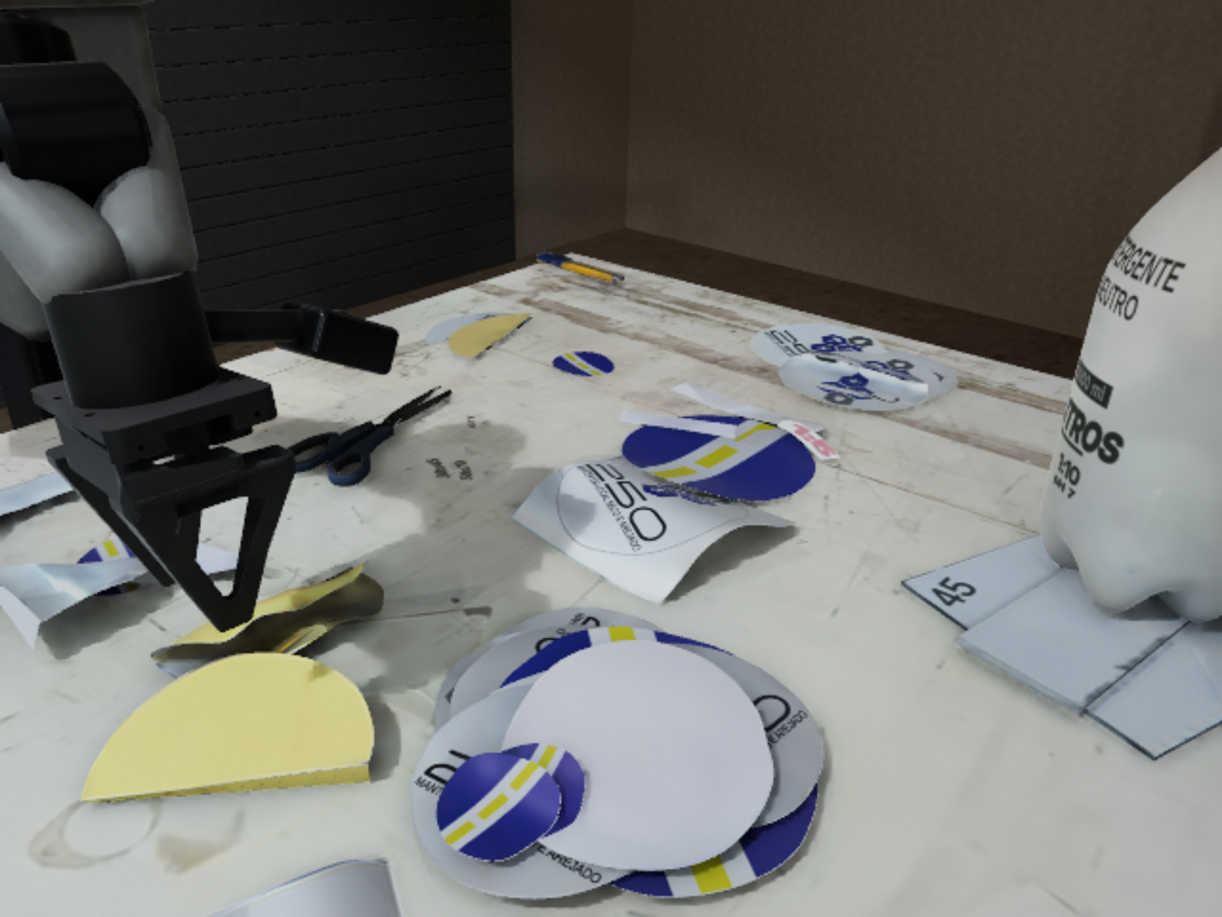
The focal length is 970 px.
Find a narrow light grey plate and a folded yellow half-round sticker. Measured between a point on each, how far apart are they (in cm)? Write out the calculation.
Narrow light grey plate: pixel (1051, 644), depth ≈ 51.0 cm
Folded yellow half-round sticker: pixel (188, 719), depth ≈ 43.3 cm
Difference across the image ≈ 41.9 cm
Depth difference = 51.0 − 43.3 = 7.7 cm
Total distance = √(difference across the image² + depth difference²) = √(41.9² + 7.7²) = 42.6 cm
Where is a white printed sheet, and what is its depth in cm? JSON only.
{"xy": [604, 509], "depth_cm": 59.3}
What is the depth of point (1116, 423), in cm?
48.6
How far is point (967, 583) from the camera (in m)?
0.563
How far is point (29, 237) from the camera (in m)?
0.355
